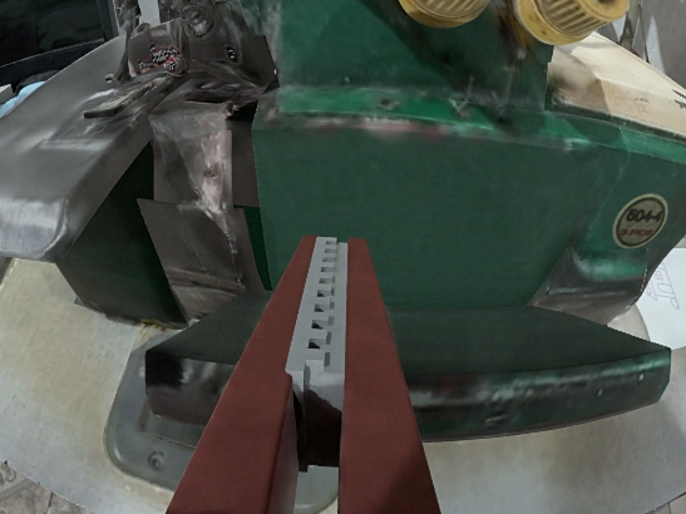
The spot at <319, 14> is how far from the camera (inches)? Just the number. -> 4
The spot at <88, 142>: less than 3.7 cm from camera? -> no
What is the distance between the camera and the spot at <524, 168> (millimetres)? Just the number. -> 105
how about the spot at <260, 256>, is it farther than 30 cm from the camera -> no
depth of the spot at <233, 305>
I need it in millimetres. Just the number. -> 125
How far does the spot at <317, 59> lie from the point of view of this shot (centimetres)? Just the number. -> 10
